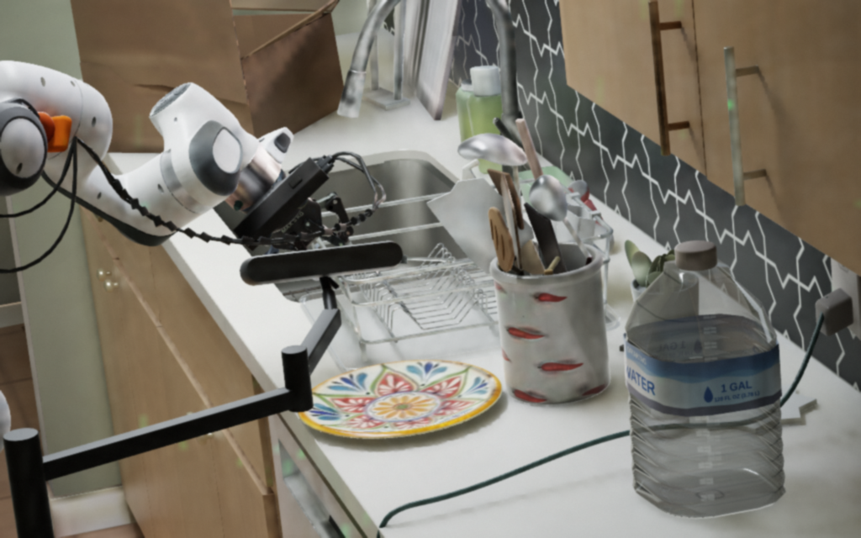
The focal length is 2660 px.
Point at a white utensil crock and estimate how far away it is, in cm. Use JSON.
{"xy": [556, 332], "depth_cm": 333.5}
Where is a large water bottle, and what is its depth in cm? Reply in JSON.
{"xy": [703, 372], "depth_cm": 292.7}
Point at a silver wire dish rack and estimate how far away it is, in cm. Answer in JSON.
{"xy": [443, 266], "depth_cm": 354.4}
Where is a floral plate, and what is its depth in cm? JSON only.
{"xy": [397, 414], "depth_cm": 338.9}
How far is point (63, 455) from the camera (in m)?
2.501
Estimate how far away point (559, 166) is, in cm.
435.9
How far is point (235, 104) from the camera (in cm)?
463.9
